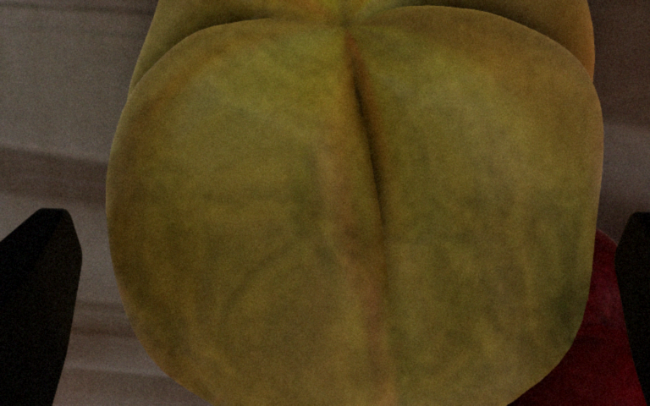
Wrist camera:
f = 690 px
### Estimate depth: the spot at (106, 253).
19.6 cm

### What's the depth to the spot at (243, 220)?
7.5 cm

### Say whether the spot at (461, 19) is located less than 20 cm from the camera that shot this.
yep

